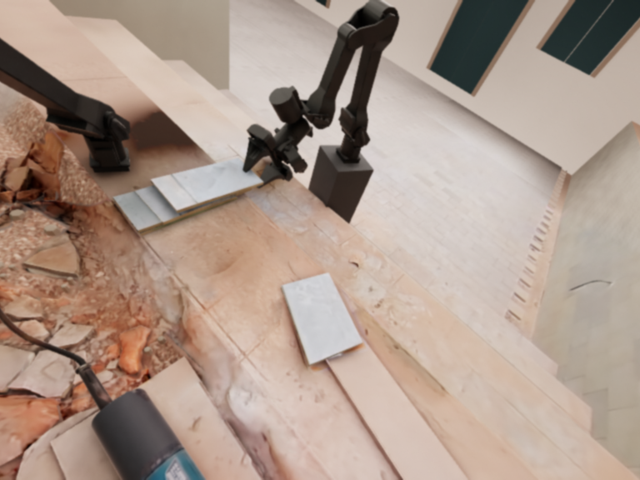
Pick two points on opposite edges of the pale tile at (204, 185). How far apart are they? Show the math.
Actual size: about 19.7 cm
Opposite edges: (163, 196), (254, 173)
Size in pixels = sqrt((254 - 163)^2 + (196 - 173)^2) = 94 px
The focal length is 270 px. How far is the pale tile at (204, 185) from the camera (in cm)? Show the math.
Distance from the camera = focal length * actual size / size in pixels = 270 * 19.7 / 94 = 56.6 cm
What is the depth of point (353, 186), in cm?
93.7
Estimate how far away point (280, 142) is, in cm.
68.7
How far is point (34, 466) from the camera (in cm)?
32.2
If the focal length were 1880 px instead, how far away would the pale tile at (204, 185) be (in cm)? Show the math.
Distance from the camera = focal length * actual size / size in pixels = 1880 * 19.7 / 94 = 394.0 cm
